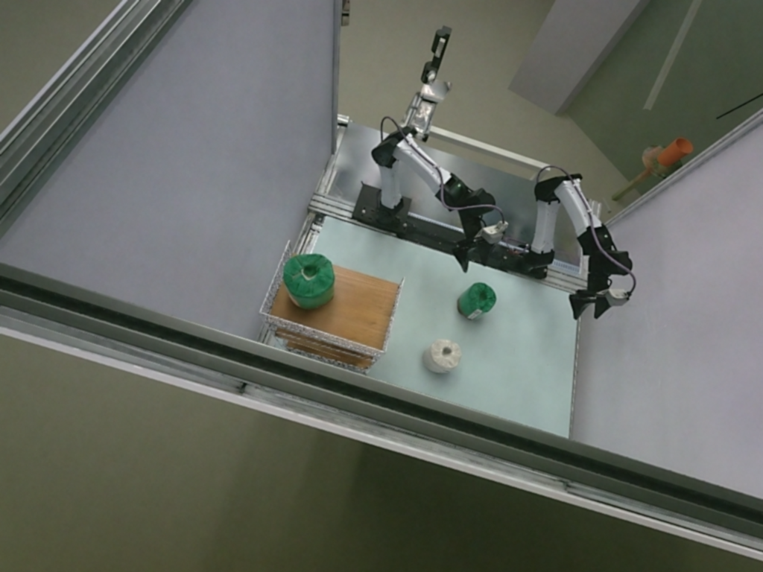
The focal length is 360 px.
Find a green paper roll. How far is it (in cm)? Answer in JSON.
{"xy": [471, 306], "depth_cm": 129.2}
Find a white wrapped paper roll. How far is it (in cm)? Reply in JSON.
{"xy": [438, 359], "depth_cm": 120.4}
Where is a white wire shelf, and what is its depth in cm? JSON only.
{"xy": [303, 334], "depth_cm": 88.1}
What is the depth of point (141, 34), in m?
0.376
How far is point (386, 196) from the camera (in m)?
1.281
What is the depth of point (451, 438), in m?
0.269
